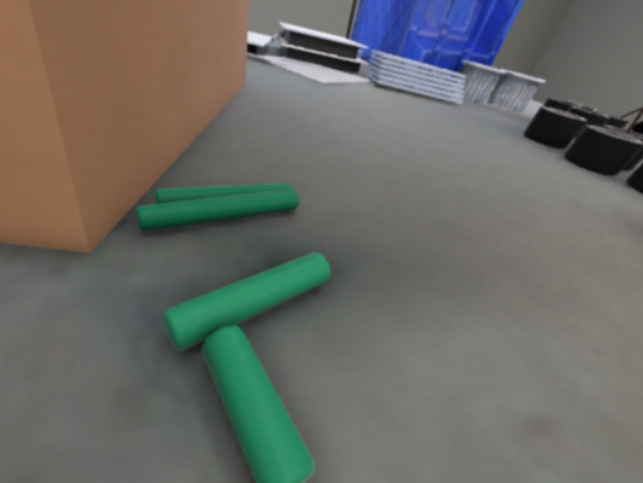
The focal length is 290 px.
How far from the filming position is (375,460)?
0.077 metres

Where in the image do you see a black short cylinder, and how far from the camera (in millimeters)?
(606,143), 354 millimeters

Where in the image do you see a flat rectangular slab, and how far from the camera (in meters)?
(326, 46), 0.569 meters

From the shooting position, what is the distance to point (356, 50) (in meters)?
0.582

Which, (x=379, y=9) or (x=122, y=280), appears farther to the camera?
(x=379, y=9)

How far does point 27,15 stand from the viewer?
63mm

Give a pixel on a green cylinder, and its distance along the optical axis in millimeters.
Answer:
(274, 199), 144 millimeters

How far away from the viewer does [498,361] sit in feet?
0.367

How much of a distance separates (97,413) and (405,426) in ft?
0.266

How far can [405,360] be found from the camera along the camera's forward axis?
4.03 inches

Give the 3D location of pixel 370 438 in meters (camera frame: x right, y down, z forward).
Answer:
(0.013, 0.053, 0.080)

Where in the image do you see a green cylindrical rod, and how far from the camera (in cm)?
(272,423), 6.5 cm

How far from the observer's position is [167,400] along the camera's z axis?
0.245ft

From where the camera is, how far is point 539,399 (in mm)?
104

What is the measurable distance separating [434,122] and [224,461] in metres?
0.436

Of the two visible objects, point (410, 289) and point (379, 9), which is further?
point (379, 9)

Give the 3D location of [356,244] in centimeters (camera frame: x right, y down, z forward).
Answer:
(1.7, 0.2, 14.8)

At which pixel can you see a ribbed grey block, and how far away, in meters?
(509, 94), 0.643 meters

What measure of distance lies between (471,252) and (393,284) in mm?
62

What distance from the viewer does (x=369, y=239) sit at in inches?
6.07

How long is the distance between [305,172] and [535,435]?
16.8 cm

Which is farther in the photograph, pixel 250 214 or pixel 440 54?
pixel 440 54
